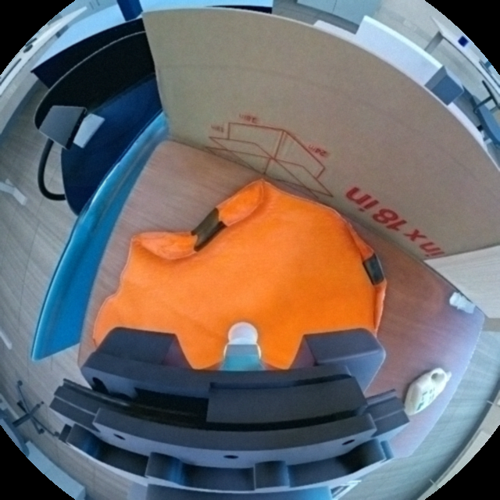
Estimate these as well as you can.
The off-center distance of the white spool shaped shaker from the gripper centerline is 4 mm to the right.
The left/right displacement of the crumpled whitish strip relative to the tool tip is 376 mm to the right.
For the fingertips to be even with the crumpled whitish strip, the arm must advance 50 mm.
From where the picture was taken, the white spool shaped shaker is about 176 mm away.
